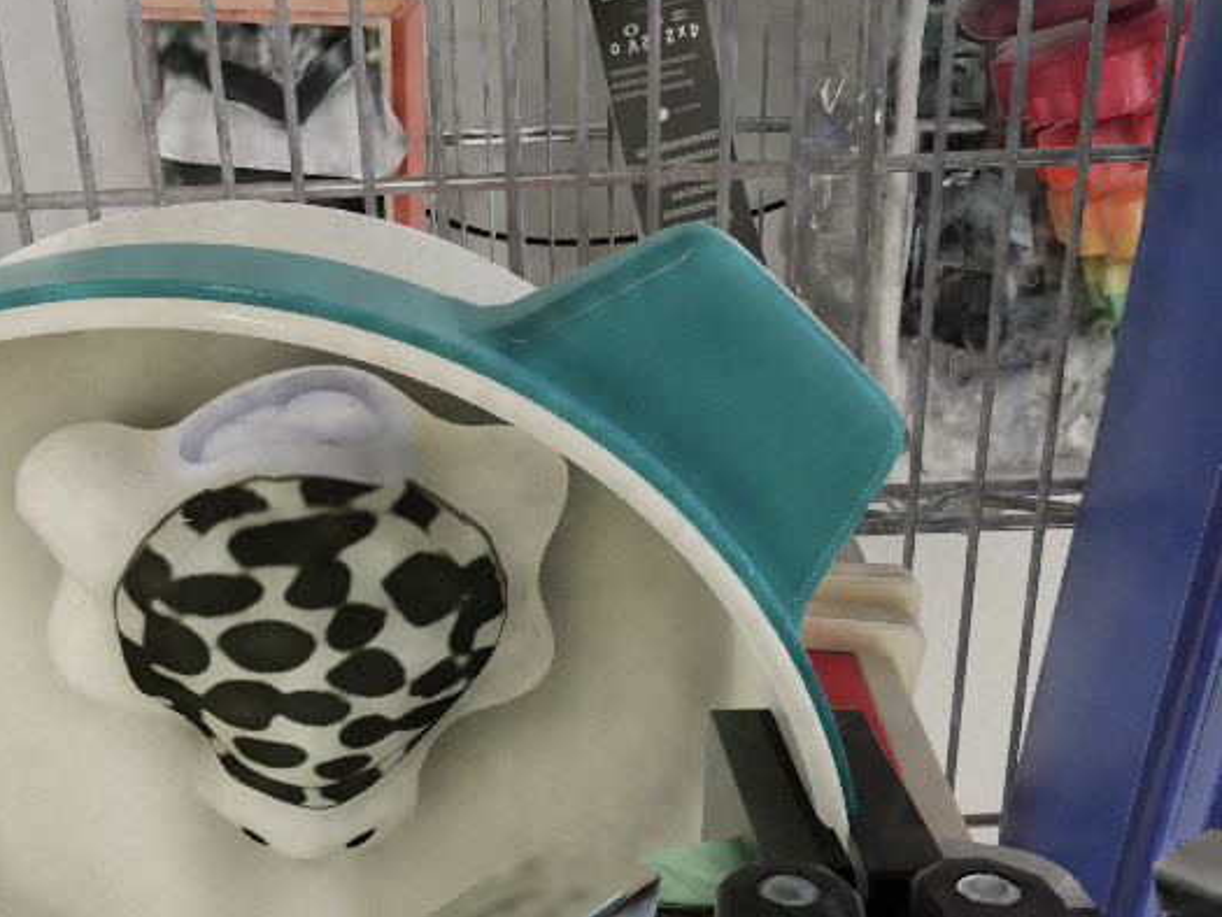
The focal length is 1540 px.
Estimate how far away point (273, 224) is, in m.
0.158
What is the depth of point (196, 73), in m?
0.789
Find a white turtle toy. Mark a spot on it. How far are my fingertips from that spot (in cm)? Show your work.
Where the fingertips would meet: pixel (779, 793), depth ≈ 17.0 cm
White turtle toy: pixel (322, 694), depth ≈ 17.3 cm
Forward = object depth - fingertip depth = 17.3 - 17.0 = 0.3 cm
Right of the fingertips ≈ -5.1 cm
Down from the fingertips ≈ -1.1 cm
Distance = √(forward² + right² + down²) = √(0.3² + (-5.1)² + (-1.1)²) = 5.2 cm
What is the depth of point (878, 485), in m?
0.134
